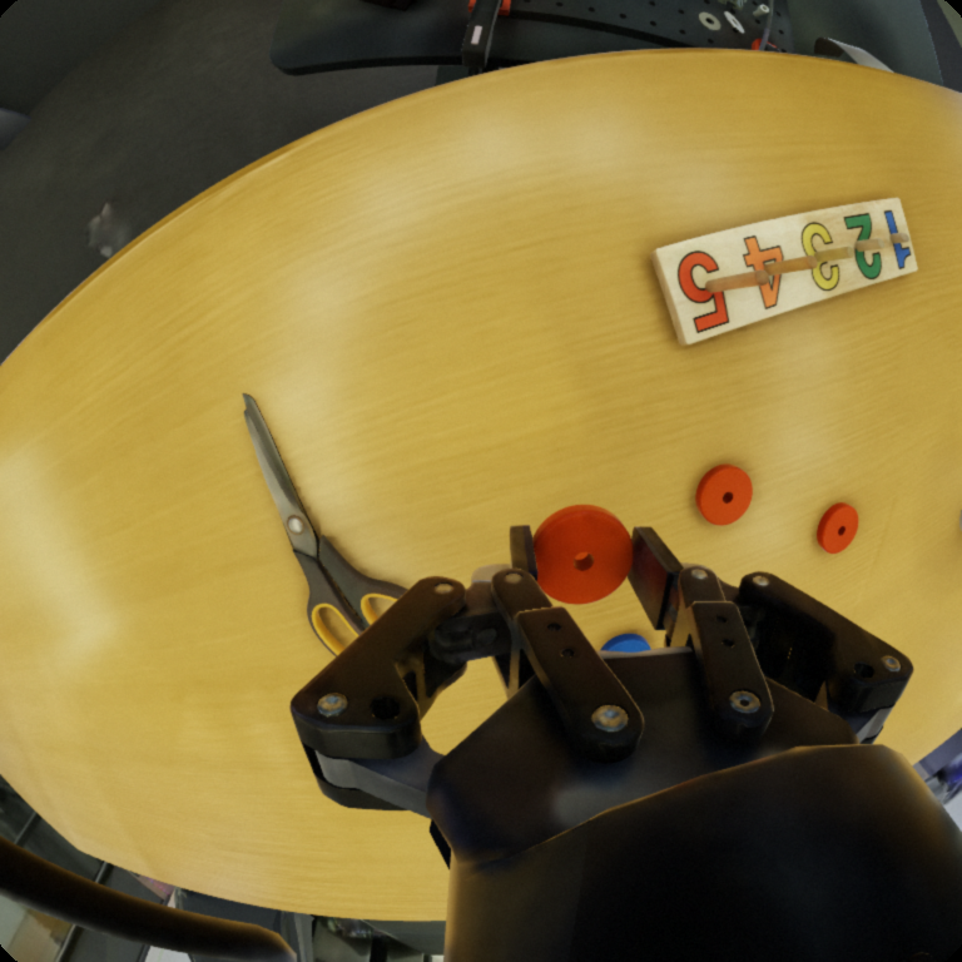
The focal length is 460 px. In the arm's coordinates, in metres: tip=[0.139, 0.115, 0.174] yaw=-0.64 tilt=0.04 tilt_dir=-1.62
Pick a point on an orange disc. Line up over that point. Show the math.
Orange disc: at (714, 481)
Spot straight below the gripper: (548, 473)
Error right in the picture ≈ 0.099 m
Error up in the picture ≈ -0.001 m
Picture right, in the arm's axes = (cos(yaw), sin(yaw)) = (cos(-0.64), sin(-0.64)) = (0.802, -0.597)
Picture up, in the arm's axes = (-sin(yaw), cos(yaw)) = (0.597, 0.802)
Move = error right · picture right + error up · picture up = 0.099 · (0.802, -0.597) + (-0.001) · (0.597, 0.802) = (0.079, -0.060) m
New position = tip + move = (0.139, 0.115) + (0.079, -0.060) = (0.218, 0.055) m
Length of the move = √(0.079² + (-0.060)²) = 0.099 m
Lined up before moving (within 0.02 m)? 0.099 ≥ 0.02, so no
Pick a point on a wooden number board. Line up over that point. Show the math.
Wooden number board: at (783, 269)
Spot straight below the gripper: (548, 473)
Error right in the picture ≈ 0.119 m
Error up in the picture ≈ 0.123 m
Picture right, in the arm's axes = (cos(yaw), sin(yaw)) = (cos(-0.64), sin(-0.64)) = (0.802, -0.597)
Picture up, in the arm's axes = (-sin(yaw), cos(yaw)) = (0.597, 0.802)
Move = error right · picture right + error up · picture up = 0.119 · (0.802, -0.597) + 0.123 · (0.597, 0.802) = (0.169, 0.028) m
New position = tip + move = (0.139, 0.115) + (0.169, 0.028) = (0.308, 0.143) m
Length of the move = √(0.169² + 0.028²) = 0.171 m
Lined up before moving (within 0.02 m)? 0.171 ≥ 0.02, so no
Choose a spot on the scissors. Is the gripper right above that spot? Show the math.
Scissors: at (303, 548)
Spot straight below the gripper: (548, 473)
Error right in the picture ≈ -0.145 m
Error up in the picture ≈ -0.047 m
Picture right, in the arm's axes = (cos(yaw), sin(yaw)) = (cos(-0.64), sin(-0.64)) = (0.802, -0.597)
Picture up, in the arm's axes = (-sin(yaw), cos(yaw)) = (0.597, 0.802)
Move = error right · picture right + error up · picture up = -0.145 · (0.802, -0.597) + (-0.047) · (0.597, 0.802) = (-0.144, 0.049) m
New position = tip + move = (0.139, 0.115) + (-0.144, 0.049) = (-0.005, 0.164) m
Length of the move = √((-0.144)² + 0.049²) = 0.152 m
Lined up (within 0.02 m)? 0.152 ≥ 0.02, so no
